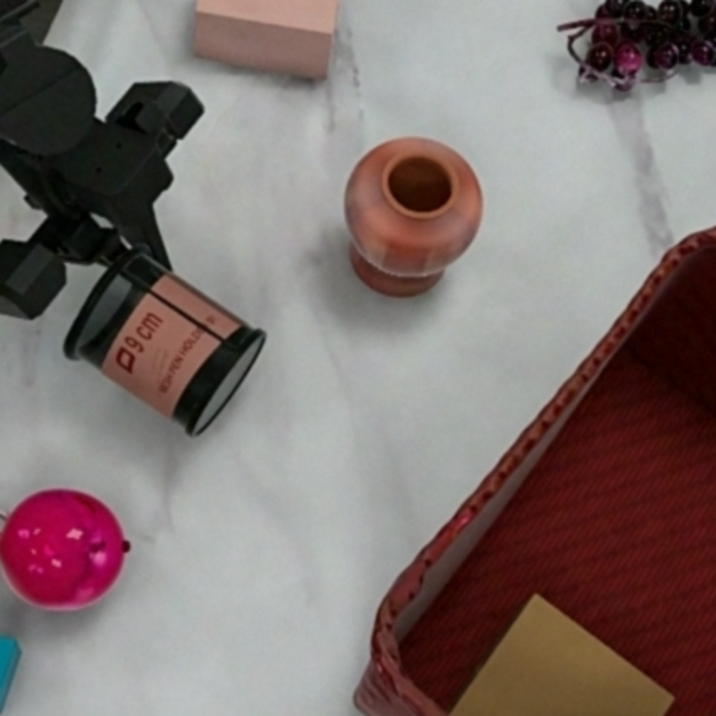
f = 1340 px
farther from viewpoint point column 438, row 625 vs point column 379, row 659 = point column 438, row 625
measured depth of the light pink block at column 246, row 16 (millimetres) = 990
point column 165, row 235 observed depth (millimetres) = 979
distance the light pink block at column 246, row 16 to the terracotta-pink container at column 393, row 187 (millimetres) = 172
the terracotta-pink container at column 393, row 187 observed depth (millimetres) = 955
